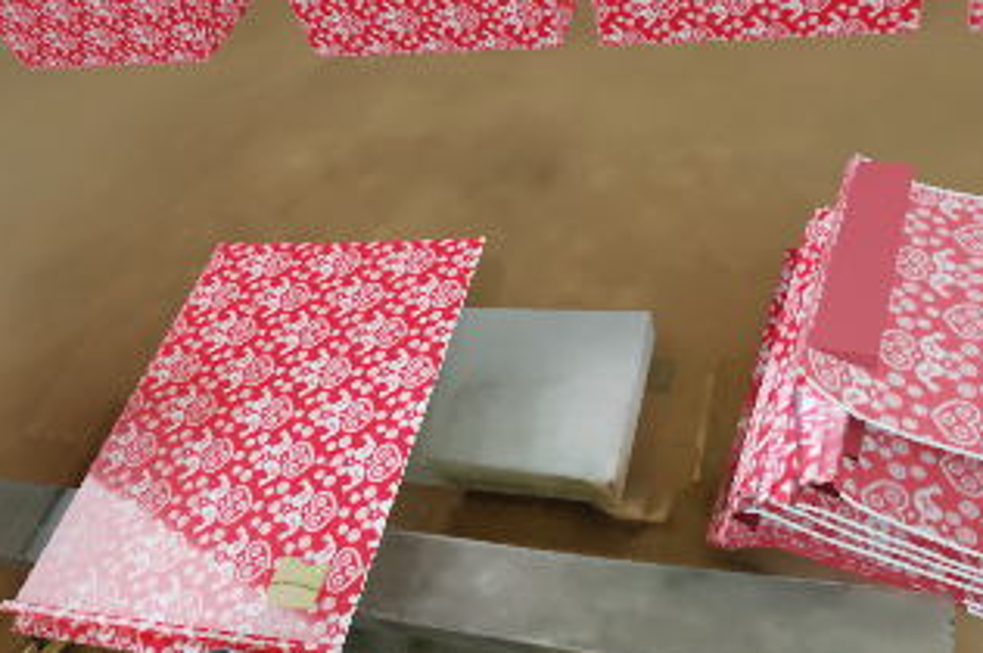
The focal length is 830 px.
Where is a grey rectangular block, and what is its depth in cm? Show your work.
Pixel: (505, 396)
Edge pixels: (433, 387), (640, 409)
Apparent span = √((640 − 433)² + (409 − 387)²) = 208 px
Physical span ≈ 33.0 cm
Distance = focal length × physical span / apparent span = 830 × 33.0 / 208 = 131.7 cm
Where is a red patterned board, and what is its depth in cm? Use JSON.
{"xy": [293, 343], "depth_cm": 145.6}
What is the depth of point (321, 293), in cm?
151.8
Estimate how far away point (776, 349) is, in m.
1.185
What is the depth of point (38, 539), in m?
1.340
